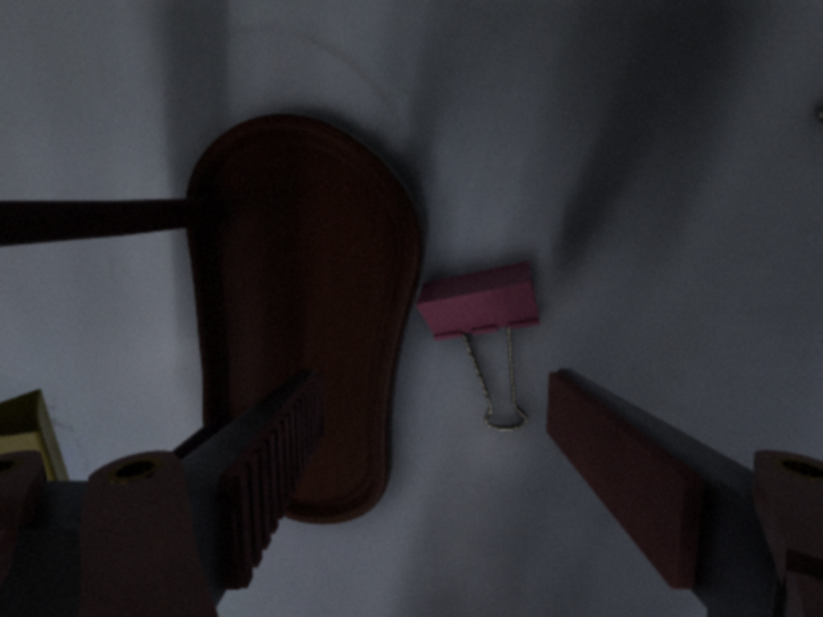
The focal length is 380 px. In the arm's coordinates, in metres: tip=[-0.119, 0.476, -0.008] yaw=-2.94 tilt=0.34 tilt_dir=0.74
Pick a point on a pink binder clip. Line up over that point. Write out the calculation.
Pink binder clip: pixel (449, 299)
Where the gripper would land: (465, 329)
Offset right in the picture ≈ -0.005 m
Offset up in the picture ≈ 0.018 m
Picture right, in the arm's axes = (cos(yaw), sin(yaw)) = (cos(-2.94), sin(-2.94)) = (-0.980, -0.200)
Picture up, in the arm's axes = (-sin(yaw), cos(yaw)) = (0.200, -0.980)
Move = offset right · picture right + offset up · picture up = -0.005 · (-0.980, -0.200) + 0.018 · (0.200, -0.980) = (0.009, -0.017) m
Target = tip + move = (-0.119, 0.476) + (0.009, -0.017) = (-0.110, 0.459) m
Length of the move = √(0.009² + (-0.017)²) = 0.019 m
Lined up before the move (within 0.02 m)? 0.019 < 0.02, so yes
